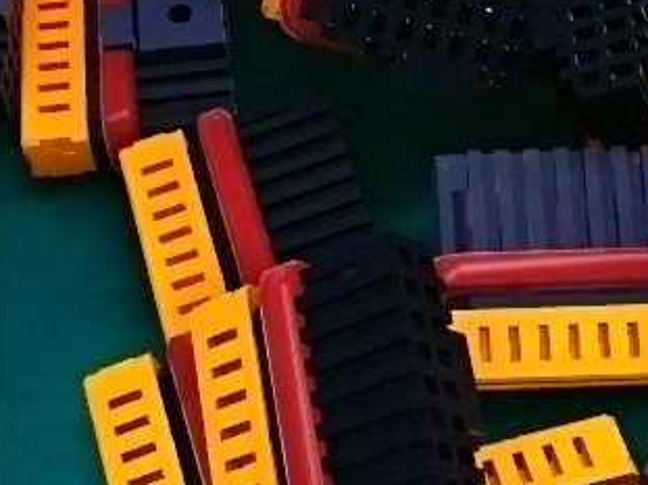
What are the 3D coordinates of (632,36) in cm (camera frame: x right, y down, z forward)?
(3.9, -2.6, 20.7)

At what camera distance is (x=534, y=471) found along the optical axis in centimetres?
19.9

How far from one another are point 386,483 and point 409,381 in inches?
0.45

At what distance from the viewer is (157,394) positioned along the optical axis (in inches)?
8.10

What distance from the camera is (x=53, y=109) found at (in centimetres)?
23.1

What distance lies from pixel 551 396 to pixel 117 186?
0.069m

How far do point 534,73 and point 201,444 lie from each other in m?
0.067

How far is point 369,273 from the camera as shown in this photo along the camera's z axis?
182 millimetres

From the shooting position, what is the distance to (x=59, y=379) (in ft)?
0.721

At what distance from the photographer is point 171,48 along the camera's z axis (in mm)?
230

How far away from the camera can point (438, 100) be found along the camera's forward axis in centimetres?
24.1

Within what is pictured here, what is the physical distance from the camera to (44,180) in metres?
0.237

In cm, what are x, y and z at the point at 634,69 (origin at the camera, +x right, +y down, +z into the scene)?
(3.9, -2.2, 20.4)

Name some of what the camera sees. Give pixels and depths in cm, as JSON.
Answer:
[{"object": "loose connector", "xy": [136, 36], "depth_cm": 23.5}]
